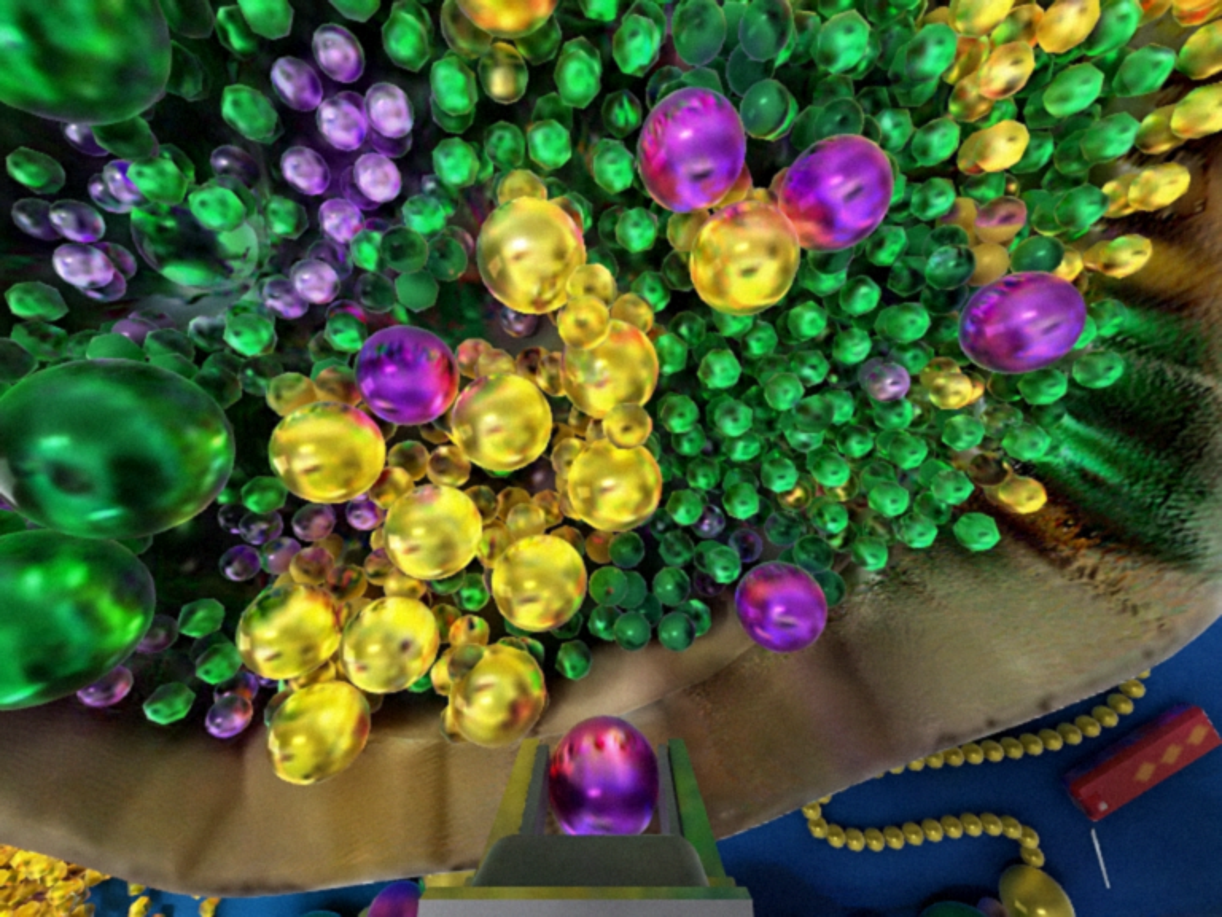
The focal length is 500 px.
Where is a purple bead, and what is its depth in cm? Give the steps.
Position in the image: (622, 784)
Opposite edges: (549, 774), (658, 774)
Span in the image = 658 - 549 = 109 px
Real span: about 2.8 cm
Distance from the camera = focal length * real span / span in the image = 500 * 2.8 / 109 = 12.8 cm
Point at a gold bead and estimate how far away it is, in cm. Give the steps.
Position in the image: (419, 530)
Opposite edges: (431, 483), (431, 579)
Span in the image = 579 - 483 = 96 px
Real span: about 2.9 cm
Distance from the camera = focal length * real span / span in the image = 500 * 2.9 / 96 = 15.1 cm
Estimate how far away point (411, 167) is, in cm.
17.6
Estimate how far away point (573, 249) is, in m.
0.129
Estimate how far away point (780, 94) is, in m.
0.135
